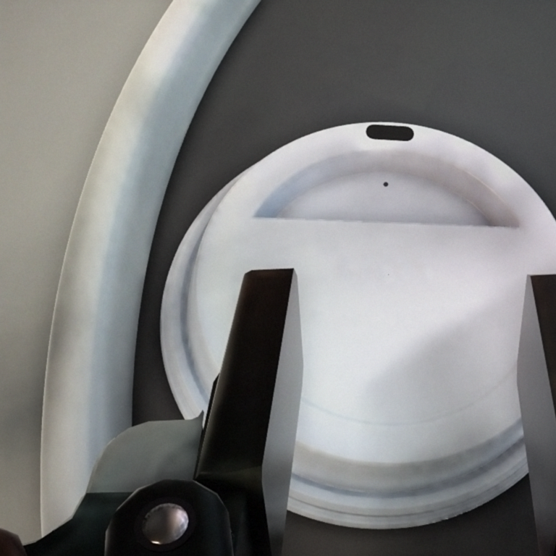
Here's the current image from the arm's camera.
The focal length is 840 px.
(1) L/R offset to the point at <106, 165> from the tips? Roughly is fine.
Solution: 6 cm to the left.
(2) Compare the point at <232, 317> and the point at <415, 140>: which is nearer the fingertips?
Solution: The point at <232, 317>.
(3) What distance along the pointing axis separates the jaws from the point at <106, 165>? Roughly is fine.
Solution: About 6 cm.
